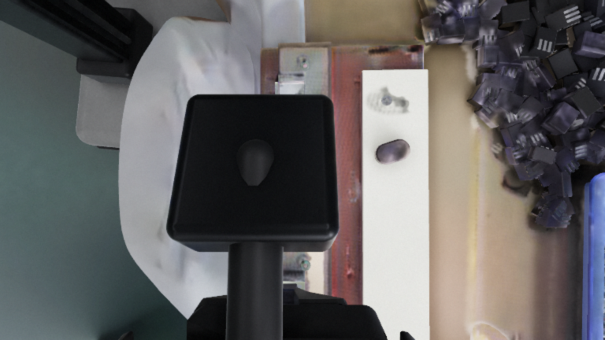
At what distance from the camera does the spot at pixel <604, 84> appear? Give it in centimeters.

Approx. 20.2 cm

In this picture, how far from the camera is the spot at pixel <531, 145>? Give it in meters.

Approx. 0.213 m

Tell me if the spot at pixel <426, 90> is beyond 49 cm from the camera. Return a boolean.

False

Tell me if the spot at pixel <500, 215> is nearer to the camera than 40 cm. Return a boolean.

True

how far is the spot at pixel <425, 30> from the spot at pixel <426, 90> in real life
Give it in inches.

Approx. 1.8 in

